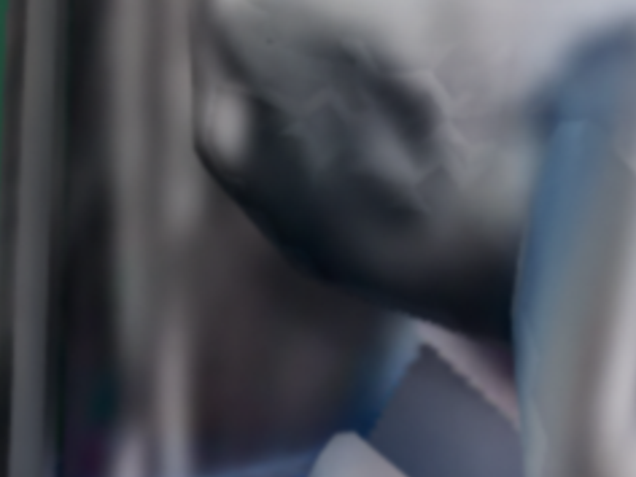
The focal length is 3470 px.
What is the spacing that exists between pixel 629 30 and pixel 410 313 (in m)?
0.056

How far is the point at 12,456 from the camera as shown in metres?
0.501

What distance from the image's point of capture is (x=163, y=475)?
537 millimetres

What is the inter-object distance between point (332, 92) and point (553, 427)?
7.8 centimetres

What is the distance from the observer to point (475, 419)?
54.1 centimetres

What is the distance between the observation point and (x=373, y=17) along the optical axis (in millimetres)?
536

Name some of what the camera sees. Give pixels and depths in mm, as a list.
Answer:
- white glove [386, 95]: 532 mm

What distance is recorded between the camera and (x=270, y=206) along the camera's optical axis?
0.542m

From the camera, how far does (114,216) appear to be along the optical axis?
0.578 meters

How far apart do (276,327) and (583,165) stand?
2.39 inches

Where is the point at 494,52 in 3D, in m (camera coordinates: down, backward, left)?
(-0.029, -0.538, -0.027)

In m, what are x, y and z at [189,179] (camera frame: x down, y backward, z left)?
(-0.010, -0.583, 0.021)

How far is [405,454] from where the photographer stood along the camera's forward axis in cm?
53.6

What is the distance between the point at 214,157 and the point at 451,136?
41mm

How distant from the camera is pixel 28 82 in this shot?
1.836 ft
